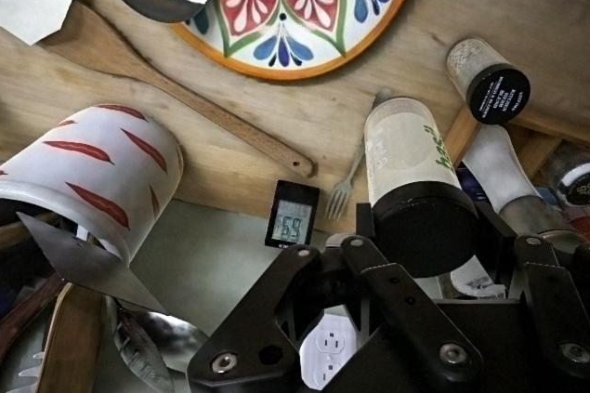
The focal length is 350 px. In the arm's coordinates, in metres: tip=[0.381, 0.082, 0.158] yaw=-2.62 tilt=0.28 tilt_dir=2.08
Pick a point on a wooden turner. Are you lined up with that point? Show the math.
Wooden turner: pixel (67, 380)
Spot straight below the gripper: (401, 149)
Offset right in the image ≈ -0.239 m
Offset up in the image ≈ -0.142 m
Image right, in the arm's axes = (cos(yaw), sin(yaw)) = (cos(-2.62), sin(-2.62)) = (-0.867, -0.498)
Image up, in the arm's axes = (-sin(yaw), cos(yaw)) = (0.498, -0.867)
Move = offset right × image right + offset up × image up = -0.239 × (-0.867, -0.498) + (-0.142) × (0.498, -0.867) = (0.136, 0.242) m
Target = tip + move = (0.381, 0.082) + (0.136, 0.242) = (0.517, 0.324) m
Length of the move = √(0.136² + 0.242²) = 0.278 m
Lined up (within 0.02 m)? 0.278 ≥ 0.02, so no
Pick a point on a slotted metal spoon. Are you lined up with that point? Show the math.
Slotted metal spoon: pixel (123, 322)
Spot straight below the gripper: (401, 149)
Offset right in the image ≈ -0.222 m
Offset up in the image ≈ -0.142 m
Image right, in the arm's axes = (cos(yaw), sin(yaw)) = (cos(-2.62), sin(-2.62)) = (-0.867, -0.498)
Image up, in the arm's axes = (-sin(yaw), cos(yaw)) = (0.498, -0.867)
Move = offset right × image right + offset up × image up = -0.222 × (-0.867, -0.498) + (-0.142) × (0.498, -0.867) = (0.122, 0.234) m
Target = tip + move = (0.381, 0.082) + (0.122, 0.234) = (0.503, 0.316) m
Length of the move = √(0.122² + 0.234²) = 0.264 m
Lined up (within 0.02 m)? 0.264 ≥ 0.02, so no
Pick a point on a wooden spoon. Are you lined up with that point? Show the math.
Wooden spoon: pixel (92, 42)
Spot straight below the gripper: (401, 149)
Offset right in the image ≈ -0.299 m
Offset up in the image ≈ 0.018 m
Image right, in the arm's axes = (cos(yaw), sin(yaw)) = (cos(-2.62), sin(-2.62)) = (-0.867, -0.498)
Image up, in the arm's axes = (-sin(yaw), cos(yaw)) = (0.498, -0.867)
Move = offset right × image right + offset up × image up = -0.299 × (-0.867, -0.498) + 0.018 × (0.498, -0.867) = (0.268, 0.133) m
Target = tip + move = (0.381, 0.082) + (0.268, 0.133) = (0.649, 0.215) m
Length of the move = √(0.268² + 0.133²) = 0.299 m
Lined up (within 0.02 m)? 0.299 ≥ 0.02, so no
